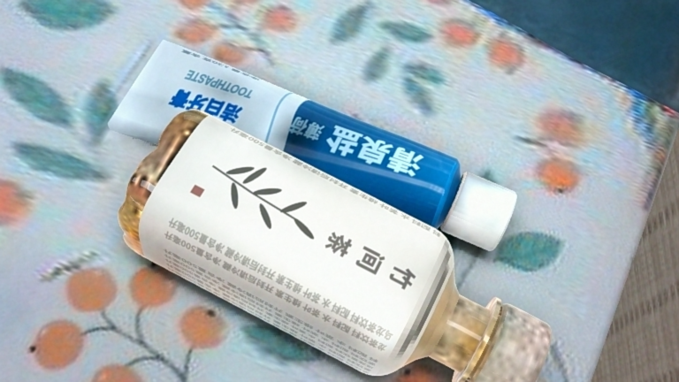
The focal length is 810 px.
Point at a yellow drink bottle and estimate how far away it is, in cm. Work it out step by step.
Pixel: (370, 314)
Edges: (276, 327), (349, 184)
Size in pixels = sqrt((349 - 276)**2 + (327 - 184)**2) = 161 px
Physical size ~ 6.7 cm
Distance = focal length * physical size / size in pixels = 810 * 6.7 / 161 = 33.7 cm
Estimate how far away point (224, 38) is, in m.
0.423
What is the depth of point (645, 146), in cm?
42.5
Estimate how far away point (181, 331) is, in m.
0.354
